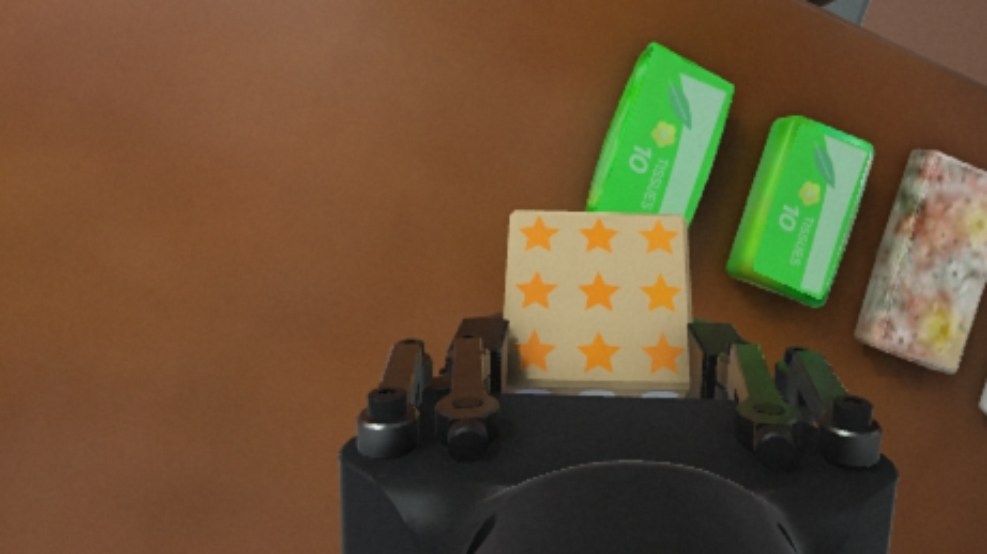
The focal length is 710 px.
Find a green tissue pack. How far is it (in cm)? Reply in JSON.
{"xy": [797, 234], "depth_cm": 33.2}
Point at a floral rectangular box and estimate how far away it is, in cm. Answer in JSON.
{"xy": [896, 315], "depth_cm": 34.8}
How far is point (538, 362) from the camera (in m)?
0.192
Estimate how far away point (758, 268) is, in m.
0.328
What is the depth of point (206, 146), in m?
0.292
